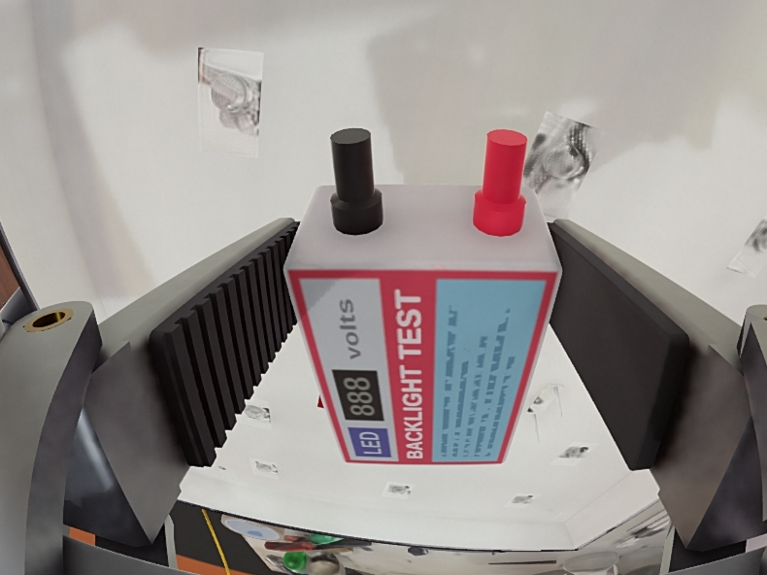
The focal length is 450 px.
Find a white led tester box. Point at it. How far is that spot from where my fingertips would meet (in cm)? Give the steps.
Where the fingertips would meet: at (423, 255), depth ≈ 11.1 cm
White led tester box: at (430, 363), depth ≈ 10.6 cm
Ahead = object depth - fingertip depth = 10.6 - 11.1 = -0.5 cm
Right of the fingertips ≈ 0.2 cm
Down from the fingertips ≈ 2.6 cm
Distance = √(ahead² + right² + down²) = √((-0.5)² + 0.2² + 2.6²) = 2.7 cm
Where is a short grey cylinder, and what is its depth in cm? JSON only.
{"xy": [330, 566], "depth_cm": 59.0}
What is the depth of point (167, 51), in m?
0.12
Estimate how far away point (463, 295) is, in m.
0.09
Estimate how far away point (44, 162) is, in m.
0.15
